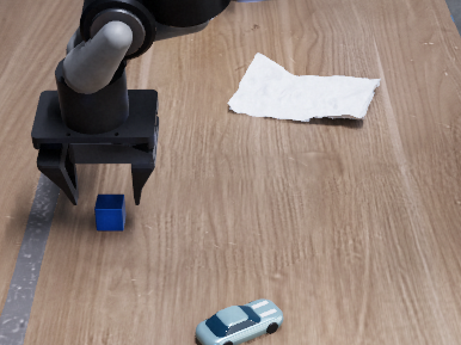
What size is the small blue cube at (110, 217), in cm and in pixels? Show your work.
Actual span ≈ 3.4 cm
Edge pixels: (110, 194), (110, 231)
Span in the image = 231 - 194 = 37 px
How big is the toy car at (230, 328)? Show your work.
Actual span ≈ 7.2 cm
Edge pixels: (199, 341), (279, 308)
Span in the image = sqrt((279 - 199)^2 + (341 - 308)^2) = 87 px
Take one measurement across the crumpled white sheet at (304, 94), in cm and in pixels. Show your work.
Actual span ≈ 15.2 cm
Edge pixels: (240, 81), (367, 108)
Span in the image = sqrt((367 - 240)^2 + (108 - 81)^2) = 130 px
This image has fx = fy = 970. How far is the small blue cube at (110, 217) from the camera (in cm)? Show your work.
Depth = focal length * actual span / span in the image = 970 * 3.4 / 37 = 89.1 cm
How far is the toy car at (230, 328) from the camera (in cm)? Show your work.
Depth = focal length * actual span / span in the image = 970 * 7.2 / 87 = 80.3 cm
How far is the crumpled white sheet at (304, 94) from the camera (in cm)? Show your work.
Depth = focal length * actual span / span in the image = 970 * 15.2 / 130 = 113.4 cm
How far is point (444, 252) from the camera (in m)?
0.855
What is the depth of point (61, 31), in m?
1.272
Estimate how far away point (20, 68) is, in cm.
118.4
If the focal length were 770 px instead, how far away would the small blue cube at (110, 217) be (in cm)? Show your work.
Depth = focal length * actual span / span in the image = 770 * 3.4 / 37 = 70.8 cm
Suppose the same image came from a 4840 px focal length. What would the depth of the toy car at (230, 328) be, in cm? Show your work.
Depth = focal length * actual span / span in the image = 4840 * 7.2 / 87 = 400.6 cm
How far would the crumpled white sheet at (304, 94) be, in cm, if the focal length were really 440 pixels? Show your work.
Depth = focal length * actual span / span in the image = 440 * 15.2 / 130 = 51.4 cm
